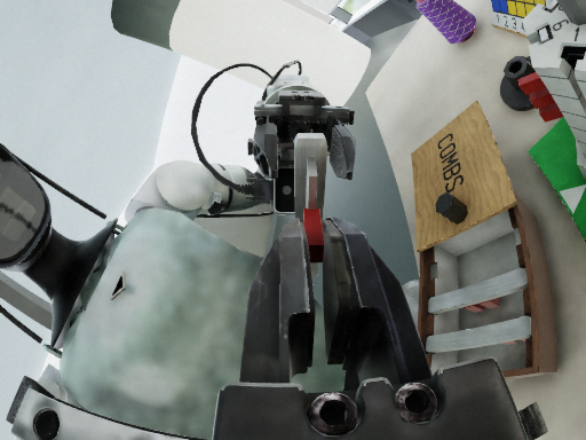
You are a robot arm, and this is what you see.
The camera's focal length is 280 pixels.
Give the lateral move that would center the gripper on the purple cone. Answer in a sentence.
Relative to the jaws, the side-to-side position of the purple cone is 0.222m right.
